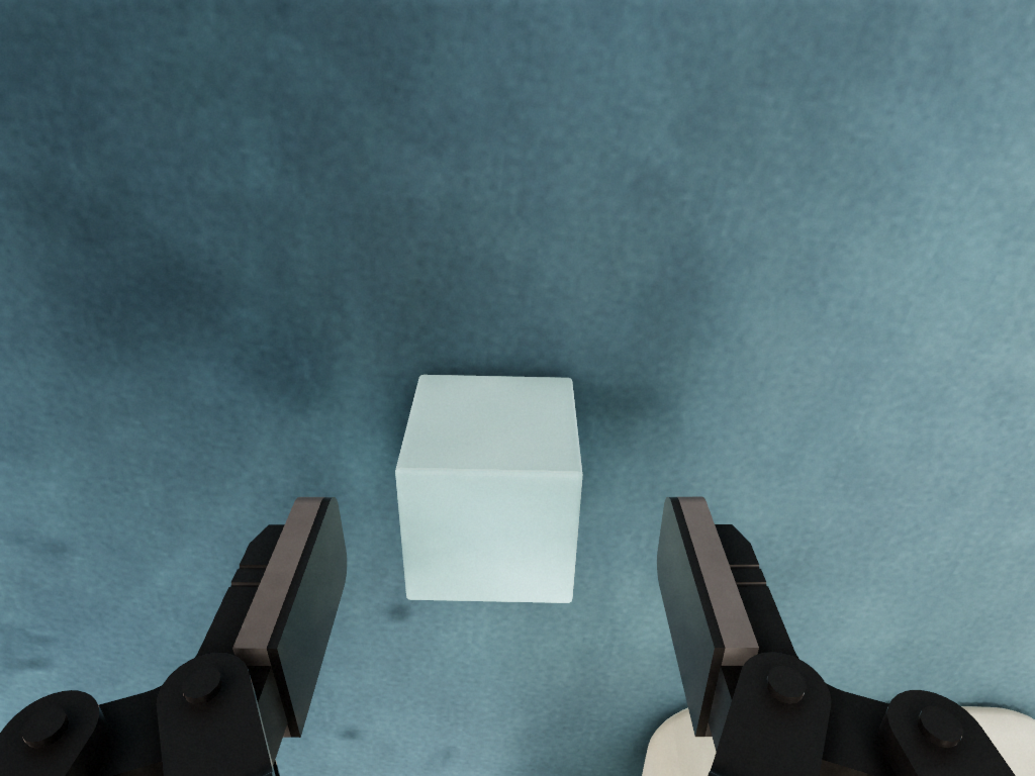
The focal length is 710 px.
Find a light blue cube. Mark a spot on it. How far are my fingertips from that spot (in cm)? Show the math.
Where the fingertips would meet: pixel (501, 533), depth ≈ 14.1 cm
Light blue cube: pixel (461, 469), depth ≈ 13.4 cm
Forward = object depth - fingertip depth = 13.4 - 14.1 = -0.7 cm
Right of the fingertips ≈ -0.7 cm
Down from the fingertips ≈ -1.4 cm
Distance = √(forward² + right² + down²) = √((-0.7)² + (-0.7)² + (-1.4)²) = 1.7 cm
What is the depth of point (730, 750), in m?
0.09
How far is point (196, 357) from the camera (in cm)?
16.3
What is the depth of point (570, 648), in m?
0.21
